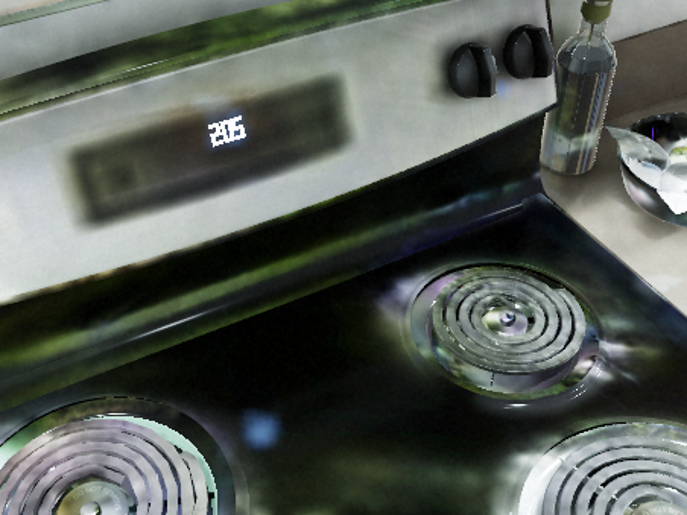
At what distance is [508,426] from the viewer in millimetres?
801

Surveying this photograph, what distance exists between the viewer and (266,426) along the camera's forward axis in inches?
31.38

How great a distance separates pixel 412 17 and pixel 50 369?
47.9 cm

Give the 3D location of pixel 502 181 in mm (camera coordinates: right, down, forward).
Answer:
(177, -86, 1010)

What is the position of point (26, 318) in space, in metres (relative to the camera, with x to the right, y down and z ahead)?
(-0.297, 0.057, 0.807)

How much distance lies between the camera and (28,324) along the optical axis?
2.663ft

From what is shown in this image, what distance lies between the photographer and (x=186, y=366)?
33.33 inches

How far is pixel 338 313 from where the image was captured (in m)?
0.90

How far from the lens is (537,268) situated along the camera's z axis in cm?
94.8

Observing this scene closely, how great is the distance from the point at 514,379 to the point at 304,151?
0.31 metres

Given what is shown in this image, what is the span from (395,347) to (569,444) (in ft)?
0.59

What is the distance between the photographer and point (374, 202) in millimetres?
939

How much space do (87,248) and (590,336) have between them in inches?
19.05

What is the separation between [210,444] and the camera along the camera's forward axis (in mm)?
780
